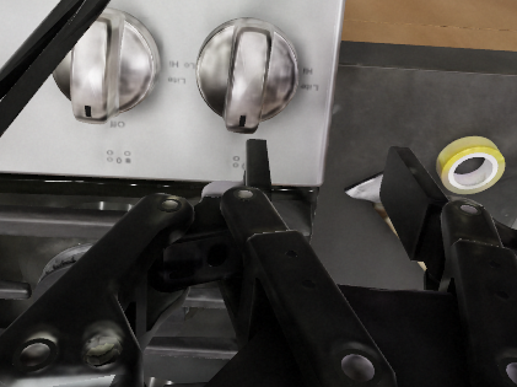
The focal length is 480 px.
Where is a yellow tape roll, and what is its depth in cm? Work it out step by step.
Position in the image: (482, 183)
Edges: (441, 179), (498, 151)
Span in the image = sqrt((498 - 441)^2 + (179 - 151)^2) = 64 px
Physical span ≈ 4.4 cm
Distance from the camera = focal length * physical span / span in the image = 480 * 4.4 / 64 = 33.0 cm
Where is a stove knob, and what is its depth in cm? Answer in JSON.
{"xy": [246, 57], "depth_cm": 20.7}
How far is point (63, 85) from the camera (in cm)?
23.0
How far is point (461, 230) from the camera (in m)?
0.11
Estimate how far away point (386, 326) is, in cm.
8.7
